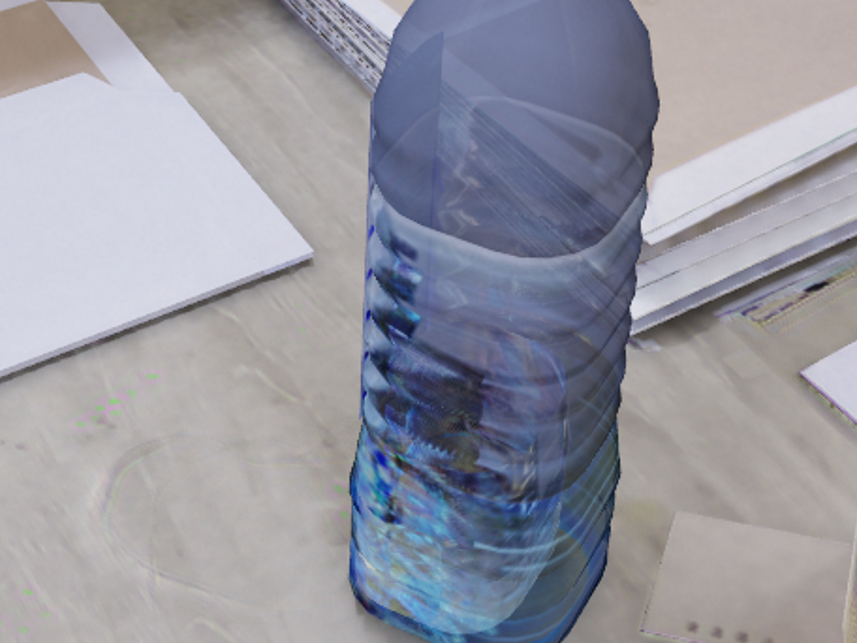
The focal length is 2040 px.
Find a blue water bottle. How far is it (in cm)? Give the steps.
Location: (506, 245)
Edge pixels: (364, 282), (631, 310)
Size in the image = √((631 - 364)² + (310 - 282)²) = 268 px
Real size ≈ 8.3 cm
Distance = focal length × real size / size in the image = 2040 × 8.3 / 268 = 63.2 cm
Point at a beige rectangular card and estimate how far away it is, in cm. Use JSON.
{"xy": [722, 561], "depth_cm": 72.4}
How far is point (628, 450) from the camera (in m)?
0.77
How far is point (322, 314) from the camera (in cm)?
83.5
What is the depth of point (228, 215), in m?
0.88
